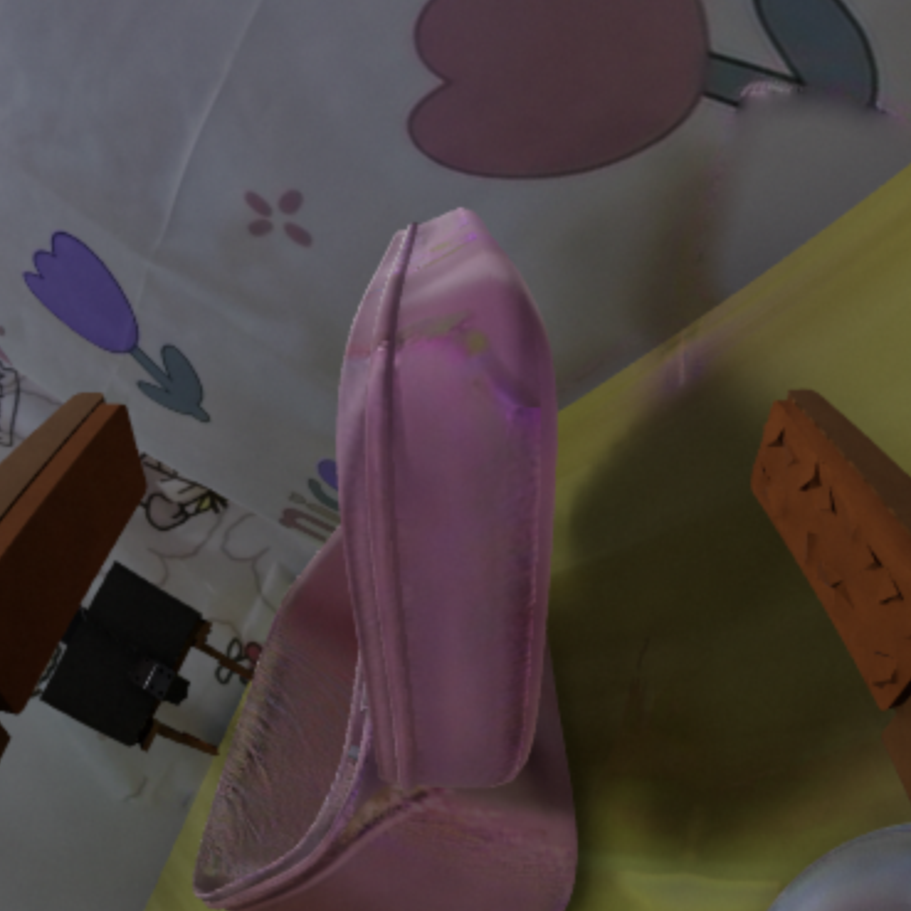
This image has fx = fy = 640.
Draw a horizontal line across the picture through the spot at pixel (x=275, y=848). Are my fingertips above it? yes
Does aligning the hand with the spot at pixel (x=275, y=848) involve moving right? no
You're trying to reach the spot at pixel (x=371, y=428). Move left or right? left
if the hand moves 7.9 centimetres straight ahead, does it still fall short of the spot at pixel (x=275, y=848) no
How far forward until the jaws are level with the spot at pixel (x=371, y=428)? 1.8 centimetres
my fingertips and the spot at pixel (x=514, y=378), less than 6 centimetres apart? yes
